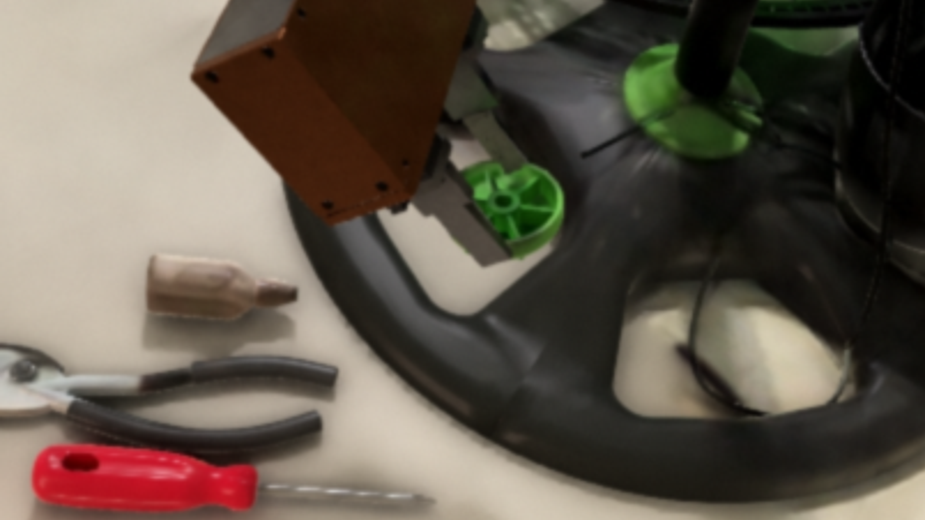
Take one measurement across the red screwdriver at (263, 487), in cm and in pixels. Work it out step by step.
Actual span ≈ 19.7 cm
Edges: (32, 472), (437, 499)
Apparent span = sqrt((437 - 32)^2 + (499 - 472)^2) = 406 px
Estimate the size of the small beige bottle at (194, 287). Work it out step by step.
Actual span ≈ 5.7 cm
Edges: (145, 283), (255, 292)
Apparent span = sqrt((255 - 145)^2 + (292 - 283)^2) = 110 px
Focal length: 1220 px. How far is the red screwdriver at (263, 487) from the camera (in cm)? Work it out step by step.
Distance = focal length * actual span / apparent span = 1220 * 19.7 / 406 = 59.2 cm
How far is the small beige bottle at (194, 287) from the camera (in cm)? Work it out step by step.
Distance = focal length * actual span / apparent span = 1220 * 5.7 / 110 = 63.2 cm
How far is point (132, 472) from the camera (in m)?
0.597
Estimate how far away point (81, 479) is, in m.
0.590
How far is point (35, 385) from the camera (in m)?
0.631
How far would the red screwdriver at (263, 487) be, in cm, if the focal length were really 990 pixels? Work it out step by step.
Distance = focal length * actual span / apparent span = 990 * 19.7 / 406 = 48.0 cm
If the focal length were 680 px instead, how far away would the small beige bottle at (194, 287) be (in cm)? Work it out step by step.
Distance = focal length * actual span / apparent span = 680 * 5.7 / 110 = 35.2 cm
